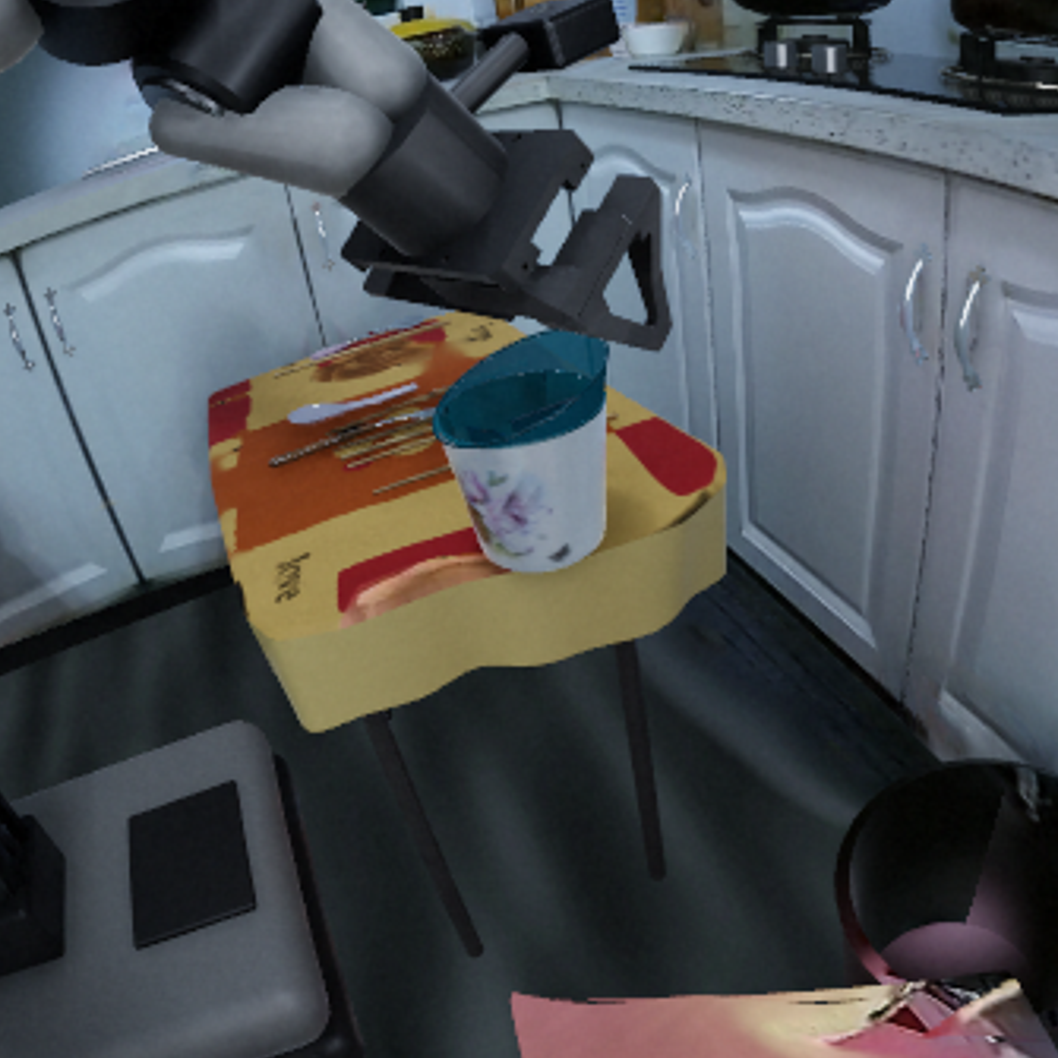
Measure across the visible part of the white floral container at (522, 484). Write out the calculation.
Physical span ~ 17.2 cm
Edges: (517, 570), (522, 338)
Span in pixels = sqrt((522 - 517)**2 + (570 - 338)**2) = 232 px
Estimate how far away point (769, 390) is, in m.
1.110
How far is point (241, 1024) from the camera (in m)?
0.740
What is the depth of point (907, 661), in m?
1.032
